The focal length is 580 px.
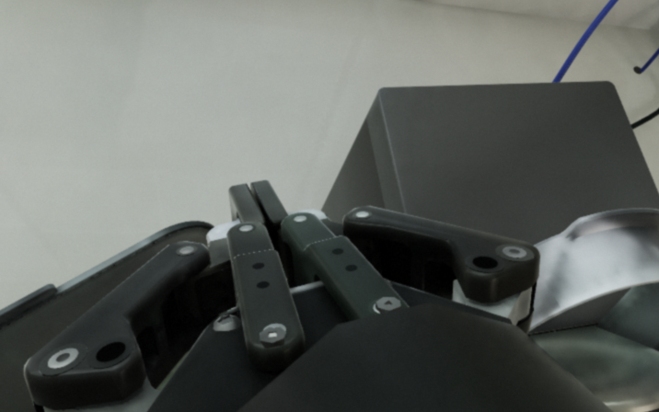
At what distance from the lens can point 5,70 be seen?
0.709 m

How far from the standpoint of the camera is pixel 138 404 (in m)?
0.124

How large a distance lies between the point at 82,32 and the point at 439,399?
79.2 centimetres

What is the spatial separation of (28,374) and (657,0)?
1030 mm

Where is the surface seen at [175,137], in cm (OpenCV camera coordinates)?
(-19.1, -8.6, 71.8)

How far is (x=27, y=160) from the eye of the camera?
0.673 metres

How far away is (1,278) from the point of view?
621mm

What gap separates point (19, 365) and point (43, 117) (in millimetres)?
442

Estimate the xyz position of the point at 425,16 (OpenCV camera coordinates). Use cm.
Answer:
(14.8, -29.3, 87.2)

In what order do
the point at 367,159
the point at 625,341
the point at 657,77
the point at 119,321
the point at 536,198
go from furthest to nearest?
the point at 657,77 → the point at 367,159 → the point at 536,198 → the point at 625,341 → the point at 119,321

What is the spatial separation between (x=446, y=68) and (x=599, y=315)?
54.4 centimetres

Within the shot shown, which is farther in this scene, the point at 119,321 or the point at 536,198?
the point at 536,198

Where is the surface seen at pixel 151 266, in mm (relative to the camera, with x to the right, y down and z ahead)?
(-48, 16, 158)

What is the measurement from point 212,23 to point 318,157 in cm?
24.6

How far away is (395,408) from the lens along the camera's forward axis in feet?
0.252

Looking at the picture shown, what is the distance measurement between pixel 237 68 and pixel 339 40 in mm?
156

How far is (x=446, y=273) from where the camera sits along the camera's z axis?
17.8 cm

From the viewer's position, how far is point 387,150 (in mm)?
394

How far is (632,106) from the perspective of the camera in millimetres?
884

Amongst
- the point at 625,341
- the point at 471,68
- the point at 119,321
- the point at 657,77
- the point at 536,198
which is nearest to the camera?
the point at 119,321

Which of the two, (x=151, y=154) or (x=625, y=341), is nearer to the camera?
(x=625, y=341)

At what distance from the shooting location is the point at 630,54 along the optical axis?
926 mm

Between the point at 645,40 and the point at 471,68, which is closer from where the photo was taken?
the point at 471,68
